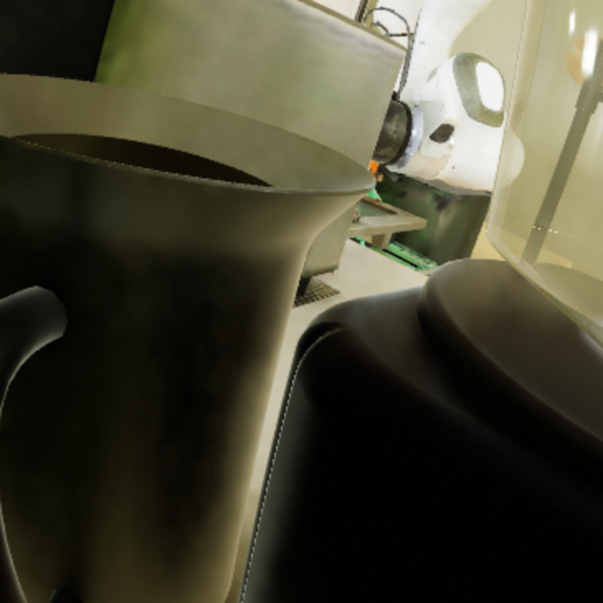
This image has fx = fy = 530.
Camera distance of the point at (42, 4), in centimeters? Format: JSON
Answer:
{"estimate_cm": 26.7}
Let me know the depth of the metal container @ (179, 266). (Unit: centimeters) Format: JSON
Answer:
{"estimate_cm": 10.7}
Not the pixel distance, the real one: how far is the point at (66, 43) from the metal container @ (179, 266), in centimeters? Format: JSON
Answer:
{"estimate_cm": 22.1}
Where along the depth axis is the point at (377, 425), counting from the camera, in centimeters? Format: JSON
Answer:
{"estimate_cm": 6.5}
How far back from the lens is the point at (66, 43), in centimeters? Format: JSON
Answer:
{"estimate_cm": 25.1}
